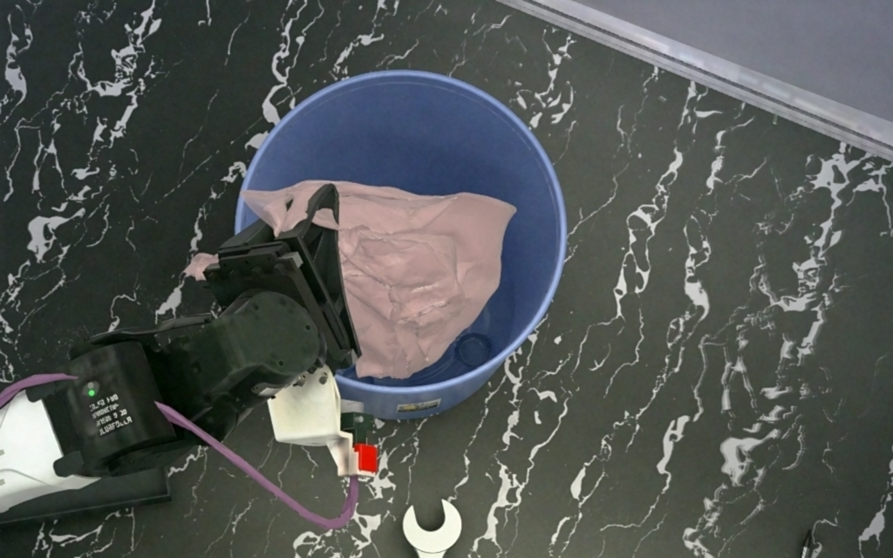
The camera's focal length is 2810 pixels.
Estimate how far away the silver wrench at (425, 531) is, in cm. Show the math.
True size ≈ 4.7 cm
Endpoints: (404, 536), (462, 524)
Size in the image = √((462 − 404)² + (536 − 524)²) = 59 px
Distance = focal length × true size / size in the image = 2810 × 4.7 / 59 = 223.8 cm
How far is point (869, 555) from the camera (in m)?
2.304
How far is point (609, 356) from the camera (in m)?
2.340
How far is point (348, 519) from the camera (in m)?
1.893
